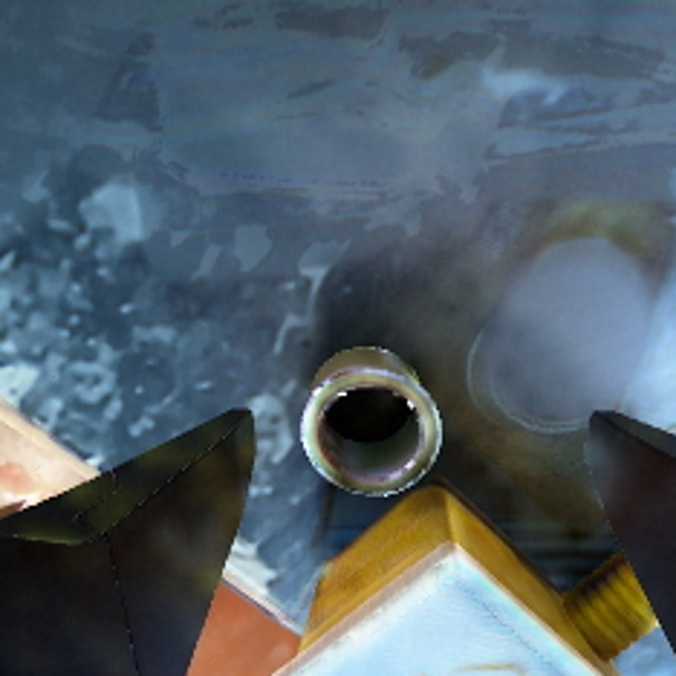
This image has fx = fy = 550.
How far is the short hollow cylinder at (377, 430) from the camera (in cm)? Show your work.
Physical size: about 4.6 cm
Edges: (317, 371), (423, 476)
Size in the image = sqrt((423 - 317)^2 + (476 - 371)^2) = 149 px
Depth = focal length * physical size / size in the image = 550 * 4.6 / 149 = 17.0 cm
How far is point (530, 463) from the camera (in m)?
0.190
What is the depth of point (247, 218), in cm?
16.2
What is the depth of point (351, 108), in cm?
15.1
